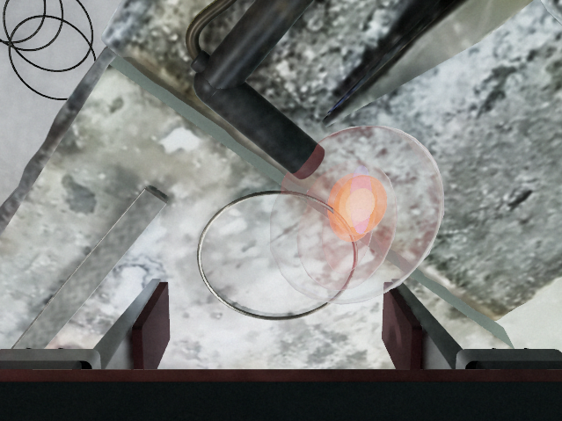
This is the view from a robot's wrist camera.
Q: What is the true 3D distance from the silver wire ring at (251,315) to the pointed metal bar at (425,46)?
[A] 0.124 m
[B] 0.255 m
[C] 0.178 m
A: A
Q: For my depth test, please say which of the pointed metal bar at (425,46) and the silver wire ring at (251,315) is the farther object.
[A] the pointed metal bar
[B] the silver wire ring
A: B
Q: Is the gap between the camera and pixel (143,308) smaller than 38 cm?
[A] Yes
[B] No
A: A
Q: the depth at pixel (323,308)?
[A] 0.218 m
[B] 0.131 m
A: A
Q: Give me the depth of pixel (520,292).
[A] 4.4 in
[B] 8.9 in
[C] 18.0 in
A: B
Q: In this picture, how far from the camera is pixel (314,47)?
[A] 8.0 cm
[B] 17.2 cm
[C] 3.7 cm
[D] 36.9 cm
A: B
